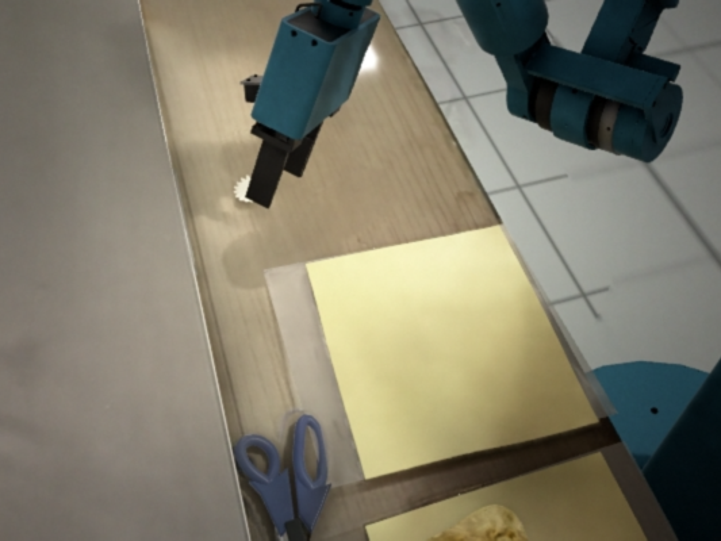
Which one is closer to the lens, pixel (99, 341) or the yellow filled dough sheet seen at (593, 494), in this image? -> pixel (99, 341)
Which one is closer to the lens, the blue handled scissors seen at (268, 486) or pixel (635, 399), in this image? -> blue handled scissors seen at (268, 486)
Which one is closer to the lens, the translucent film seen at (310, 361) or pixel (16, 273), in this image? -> pixel (16, 273)
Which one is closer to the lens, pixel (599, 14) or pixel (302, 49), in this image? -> pixel (302, 49)
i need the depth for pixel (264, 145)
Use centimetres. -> 68.5
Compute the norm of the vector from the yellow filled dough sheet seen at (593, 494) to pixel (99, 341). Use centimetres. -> 41.1
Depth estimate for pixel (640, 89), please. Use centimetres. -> 70.3
